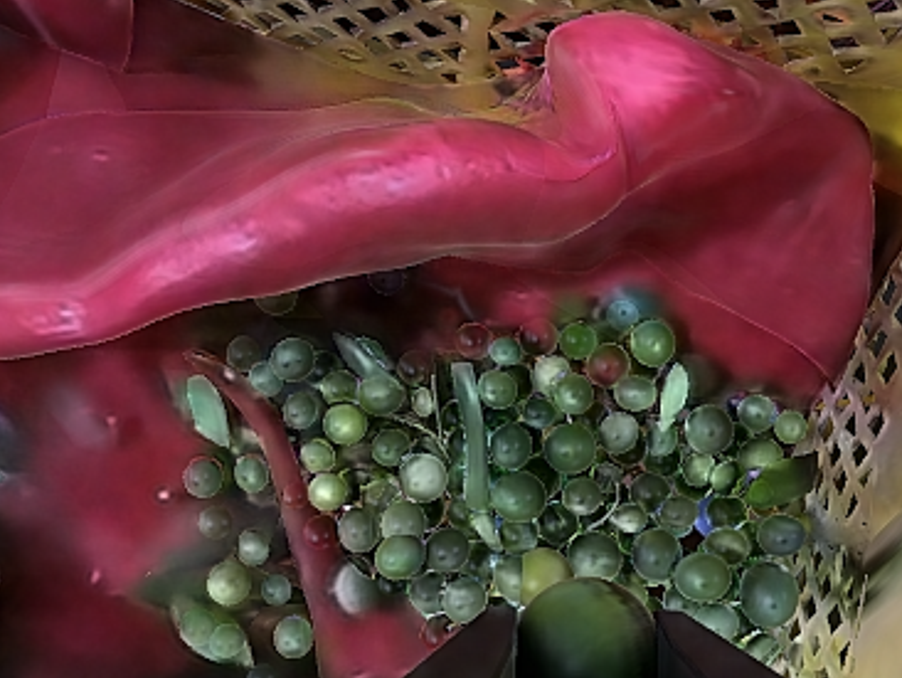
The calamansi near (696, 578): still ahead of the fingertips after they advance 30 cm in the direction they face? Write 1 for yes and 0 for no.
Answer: 0
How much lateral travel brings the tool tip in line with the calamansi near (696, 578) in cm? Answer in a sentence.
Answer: I need to move sideways to line up with the calamansi near (696, 578), and the move is 5.9 cm to the right.
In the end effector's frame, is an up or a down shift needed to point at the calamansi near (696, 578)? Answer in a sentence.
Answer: In the end effector's frame, pointing straight at the calamansi near (696, 578) requires the gripper to move down.
